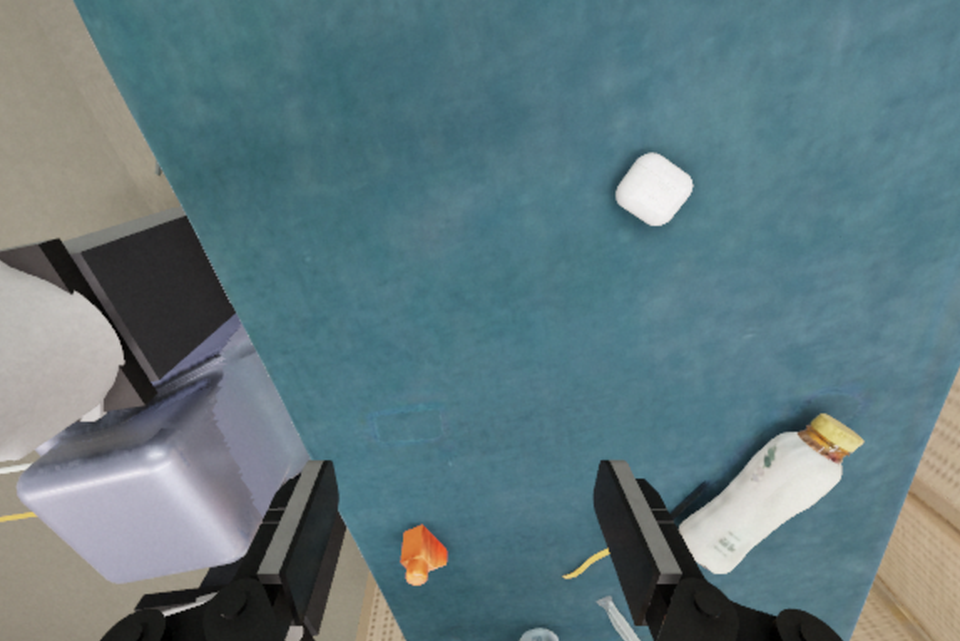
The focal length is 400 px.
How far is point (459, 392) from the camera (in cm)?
42.5
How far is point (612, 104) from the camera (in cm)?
30.6
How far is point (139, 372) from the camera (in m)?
0.406
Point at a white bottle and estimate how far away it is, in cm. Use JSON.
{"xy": [766, 481], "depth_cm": 42.8}
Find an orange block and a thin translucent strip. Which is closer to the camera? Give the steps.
Orange block: at (420, 539), depth ≈ 49.8 cm
Thin translucent strip: at (629, 635), depth ≈ 61.9 cm
Comparison: 49.8 < 61.9
Answer: orange block
